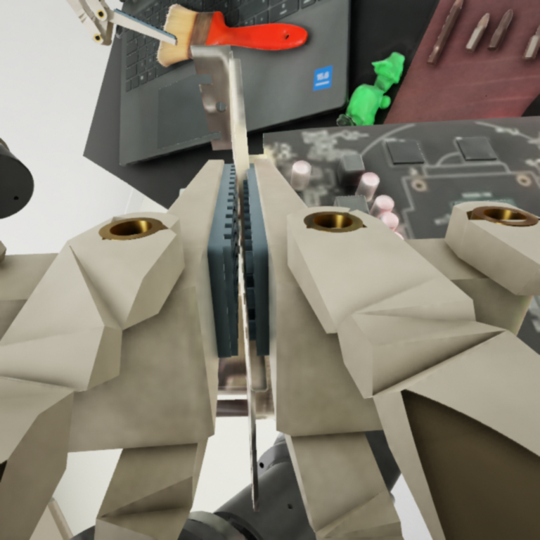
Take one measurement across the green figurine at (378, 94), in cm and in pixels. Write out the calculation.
Physical size ≈ 3.0 cm
Opposite edges: (361, 84), (390, 102)
Size in the image = sqrt((390 - 361)^2 + (102 - 84)^2) = 34 px
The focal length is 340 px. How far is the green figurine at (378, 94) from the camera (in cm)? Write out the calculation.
Distance = focal length * physical size / size in the image = 340 * 3.0 / 34 = 30.0 cm
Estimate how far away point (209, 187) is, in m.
0.067
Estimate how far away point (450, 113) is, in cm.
26.9
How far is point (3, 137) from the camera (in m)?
1.242
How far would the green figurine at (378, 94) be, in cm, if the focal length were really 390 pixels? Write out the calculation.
Distance = focal length * physical size / size in the image = 390 * 3.0 / 34 = 34.4 cm
